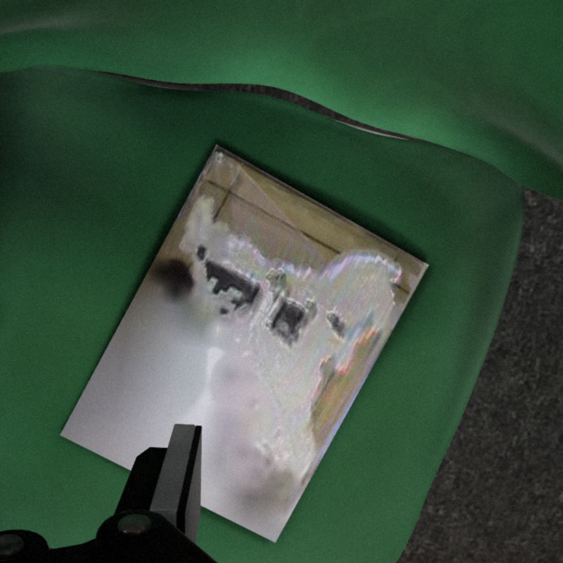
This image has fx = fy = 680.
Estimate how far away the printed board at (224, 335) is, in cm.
61.0
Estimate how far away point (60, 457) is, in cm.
60.8
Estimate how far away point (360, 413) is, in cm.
62.6
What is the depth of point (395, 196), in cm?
61.4
